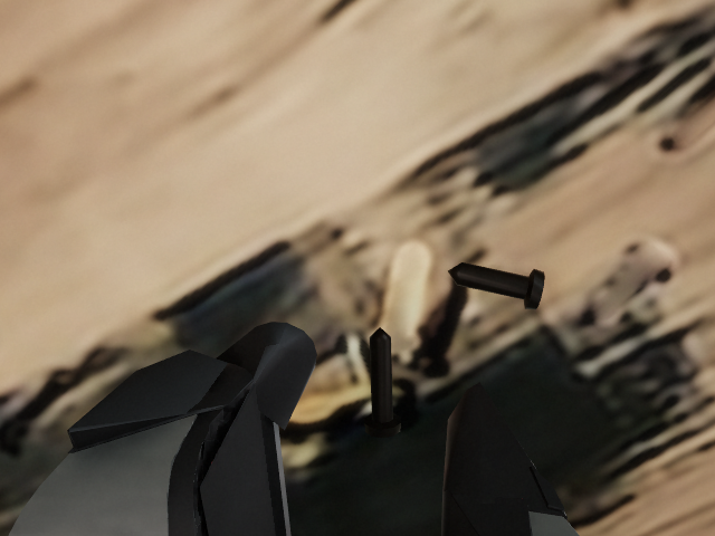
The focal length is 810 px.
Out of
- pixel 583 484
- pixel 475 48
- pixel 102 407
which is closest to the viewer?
pixel 102 407

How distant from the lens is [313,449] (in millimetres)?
145

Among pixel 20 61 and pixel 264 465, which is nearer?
pixel 264 465

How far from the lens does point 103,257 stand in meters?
0.13

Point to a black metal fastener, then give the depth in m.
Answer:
(381, 370), 0.134 m

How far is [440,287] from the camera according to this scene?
0.437 ft

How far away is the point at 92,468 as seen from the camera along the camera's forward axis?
0.08m

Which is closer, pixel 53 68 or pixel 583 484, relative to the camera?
pixel 53 68

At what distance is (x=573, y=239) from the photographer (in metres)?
0.13

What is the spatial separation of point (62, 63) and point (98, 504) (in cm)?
7.0

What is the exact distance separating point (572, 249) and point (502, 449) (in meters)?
0.04

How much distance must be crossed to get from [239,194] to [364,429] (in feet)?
0.16

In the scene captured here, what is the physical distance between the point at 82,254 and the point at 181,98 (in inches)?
1.22

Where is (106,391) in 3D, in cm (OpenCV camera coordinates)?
(-4.4, 2.2, 14.2)

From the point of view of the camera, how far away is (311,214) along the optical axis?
0.13m

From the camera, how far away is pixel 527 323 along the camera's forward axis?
0.14 m

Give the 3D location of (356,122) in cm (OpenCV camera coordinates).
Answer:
(0.0, -2.2, 12.3)

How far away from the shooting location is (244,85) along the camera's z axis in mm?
122
